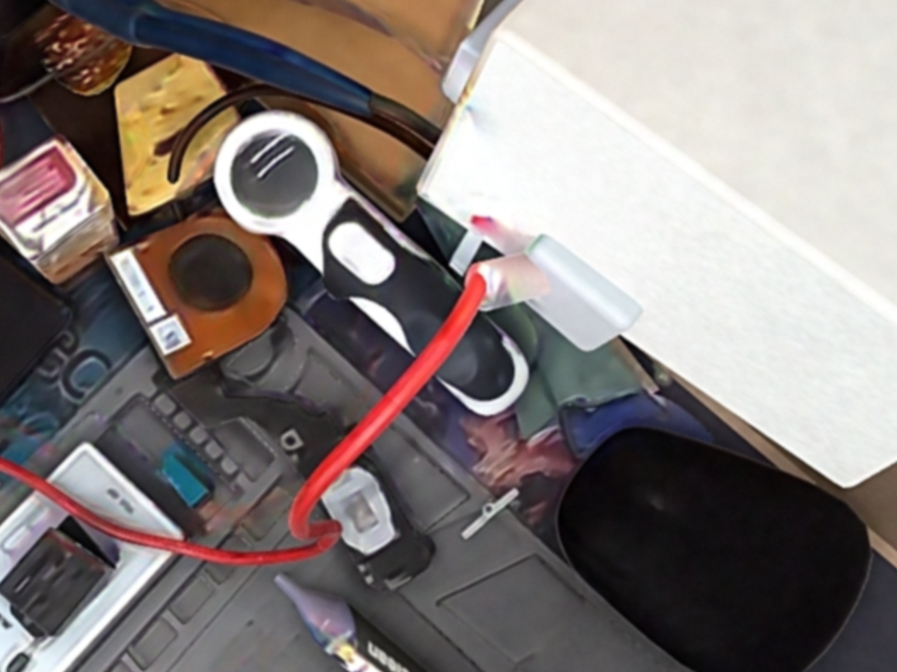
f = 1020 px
Input: What's the distance between the black computer mouse at (x=768, y=568) and the small box at (x=71, y=225)? Answer in centimetres.
Output: 27.6
Input: I need the width of the small box at (x=71, y=225). Answer in centimetres.
Output: 3.8
Input: Jaw opening for the black computer mouse at (x=768, y=568)? Answer in centimetres.
Output: 11.0
